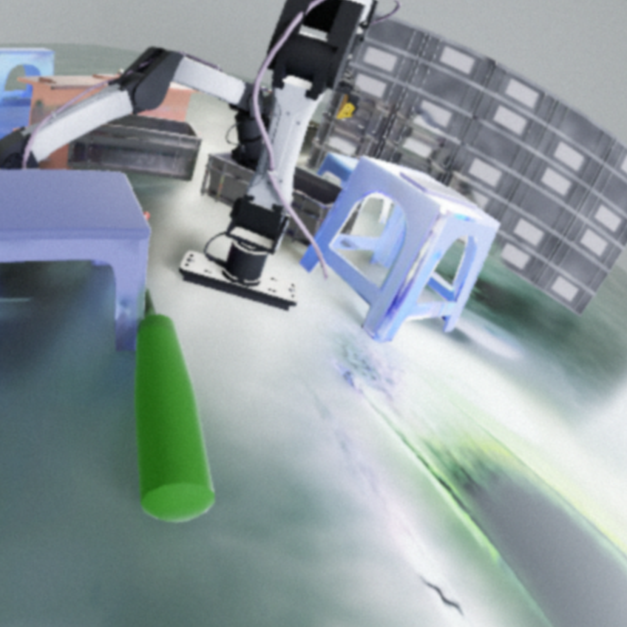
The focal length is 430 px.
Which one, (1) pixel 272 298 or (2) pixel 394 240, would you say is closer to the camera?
(1) pixel 272 298

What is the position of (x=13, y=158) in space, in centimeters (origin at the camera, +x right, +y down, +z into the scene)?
(-46.8, -26.7, 54.4)

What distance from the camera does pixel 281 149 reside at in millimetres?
561

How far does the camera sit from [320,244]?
836 mm

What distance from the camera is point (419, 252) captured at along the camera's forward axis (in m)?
0.68

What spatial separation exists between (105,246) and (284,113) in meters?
0.29

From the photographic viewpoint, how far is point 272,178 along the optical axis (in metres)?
0.58

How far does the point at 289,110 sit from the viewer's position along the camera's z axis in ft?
1.71

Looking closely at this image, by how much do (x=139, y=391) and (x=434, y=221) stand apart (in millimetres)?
501

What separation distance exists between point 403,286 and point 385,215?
27.63 inches

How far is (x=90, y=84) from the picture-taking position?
3.350 ft

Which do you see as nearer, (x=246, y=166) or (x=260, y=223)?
(x=260, y=223)

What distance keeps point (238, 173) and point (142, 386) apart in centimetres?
68.7

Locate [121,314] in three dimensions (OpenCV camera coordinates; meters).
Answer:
(-0.221, -0.002, 0.464)

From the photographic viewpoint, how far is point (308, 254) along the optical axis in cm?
86.0

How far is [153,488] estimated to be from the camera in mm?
306

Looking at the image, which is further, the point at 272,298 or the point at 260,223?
the point at 272,298

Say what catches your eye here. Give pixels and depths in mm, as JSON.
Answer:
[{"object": "blue stool", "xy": [70, 226], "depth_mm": 379}]
